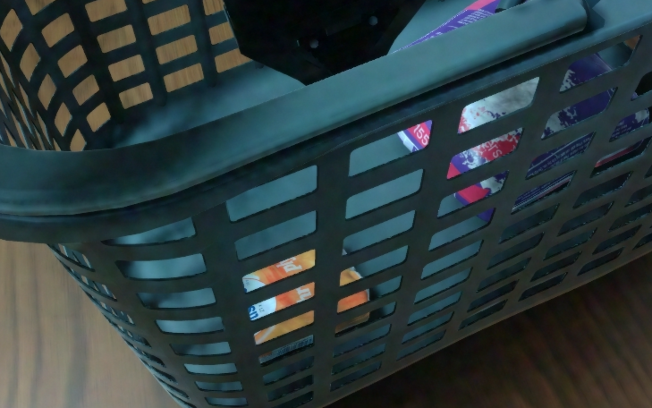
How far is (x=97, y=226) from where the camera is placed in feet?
0.536

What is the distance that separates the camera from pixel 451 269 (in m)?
0.314

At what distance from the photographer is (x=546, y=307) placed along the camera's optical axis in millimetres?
457

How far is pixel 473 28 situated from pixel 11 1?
297 mm

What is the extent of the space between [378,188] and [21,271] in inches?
9.06

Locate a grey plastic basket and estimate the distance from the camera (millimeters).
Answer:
(181,232), 459 millimeters

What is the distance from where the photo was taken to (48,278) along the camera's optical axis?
0.473m

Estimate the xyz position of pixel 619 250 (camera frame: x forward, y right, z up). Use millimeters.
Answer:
(446, 164, -26)

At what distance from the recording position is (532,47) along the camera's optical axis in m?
0.187

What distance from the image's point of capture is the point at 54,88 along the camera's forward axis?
0.575 metres

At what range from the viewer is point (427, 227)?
271mm

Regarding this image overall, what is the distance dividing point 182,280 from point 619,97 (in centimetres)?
15.6

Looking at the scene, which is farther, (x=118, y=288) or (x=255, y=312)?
(x=255, y=312)

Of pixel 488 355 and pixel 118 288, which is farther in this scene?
pixel 488 355

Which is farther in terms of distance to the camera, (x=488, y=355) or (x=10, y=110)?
(x=488, y=355)

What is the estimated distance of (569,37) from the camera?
193 millimetres

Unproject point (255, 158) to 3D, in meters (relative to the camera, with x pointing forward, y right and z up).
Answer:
(0.167, -0.015, 0.010)

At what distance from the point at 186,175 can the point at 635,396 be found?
1.130ft
